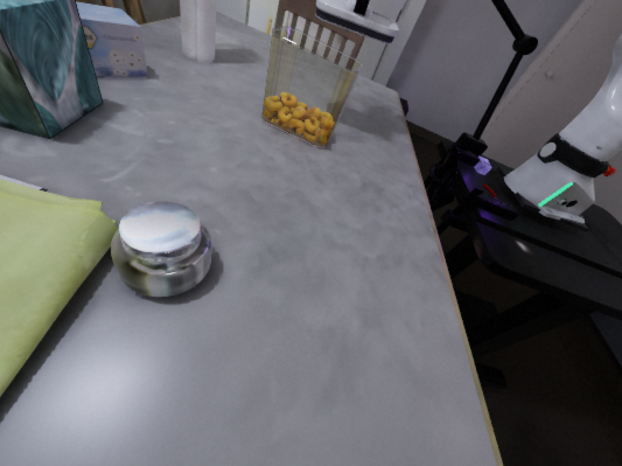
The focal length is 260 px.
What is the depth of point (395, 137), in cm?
71.0
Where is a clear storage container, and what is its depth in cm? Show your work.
Position in the image: (313, 76)
Opposite edges: (267, 70), (345, 105)
Size in the image = √((345 − 267)² + (105 − 70)²) = 85 px
Real size ≈ 15.0 cm
Depth = focal length × real size / size in the image = 260 × 15.0 / 85 = 45.9 cm
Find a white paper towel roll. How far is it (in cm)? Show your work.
Position in the image: (194, 46)
Opposite edges: (181, 31), (215, 31)
Size in the image = 215 − 181 = 34 px
Real size ≈ 7.3 cm
Depth = focal length × real size / size in the image = 260 × 7.3 / 34 = 55.8 cm
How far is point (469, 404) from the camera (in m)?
0.276
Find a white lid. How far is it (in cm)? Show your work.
Position in the image: (369, 23)
Opposite edges: (316, 3), (397, 33)
Size in the image = √((397 − 316)² + (33 − 3)²) = 86 px
Real size ≈ 15.5 cm
Depth = focal length × real size / size in the image = 260 × 15.5 / 86 = 46.9 cm
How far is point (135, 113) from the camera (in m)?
0.403
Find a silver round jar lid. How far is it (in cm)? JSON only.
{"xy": [142, 235], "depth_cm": 21.2}
